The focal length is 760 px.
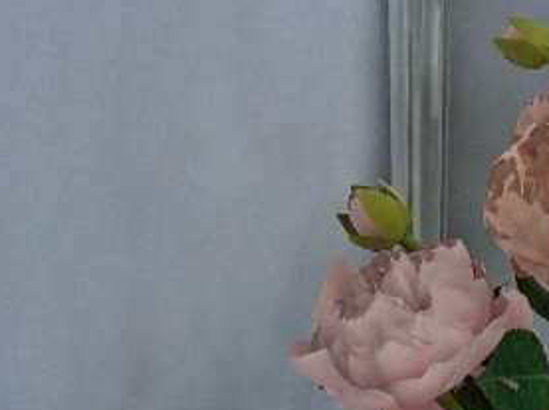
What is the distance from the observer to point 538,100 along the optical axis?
36.1cm

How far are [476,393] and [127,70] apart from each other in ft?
0.532

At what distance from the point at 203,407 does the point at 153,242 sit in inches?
3.22

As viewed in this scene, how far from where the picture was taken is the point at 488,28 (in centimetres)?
43.7

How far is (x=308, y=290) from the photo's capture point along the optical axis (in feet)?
1.266

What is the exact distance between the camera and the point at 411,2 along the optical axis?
42.6 centimetres

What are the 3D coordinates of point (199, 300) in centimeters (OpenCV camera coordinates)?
(-2.8, 3.5, 28.1)

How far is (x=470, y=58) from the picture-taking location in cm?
44.9

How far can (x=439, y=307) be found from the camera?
227 mm

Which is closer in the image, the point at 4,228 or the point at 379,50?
the point at 4,228

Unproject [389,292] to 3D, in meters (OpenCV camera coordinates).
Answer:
(0.036, 0.027, 0.236)

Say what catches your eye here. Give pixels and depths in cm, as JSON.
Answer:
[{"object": "pink flowers", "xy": [413, 349], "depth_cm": 22.2}]

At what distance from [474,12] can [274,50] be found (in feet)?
0.579

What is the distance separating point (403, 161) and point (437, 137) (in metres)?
0.028

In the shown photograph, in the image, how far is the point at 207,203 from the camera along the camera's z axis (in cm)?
27.7

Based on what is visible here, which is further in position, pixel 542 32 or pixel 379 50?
pixel 379 50

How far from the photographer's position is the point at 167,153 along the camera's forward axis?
249 mm

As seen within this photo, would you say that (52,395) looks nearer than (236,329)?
Yes
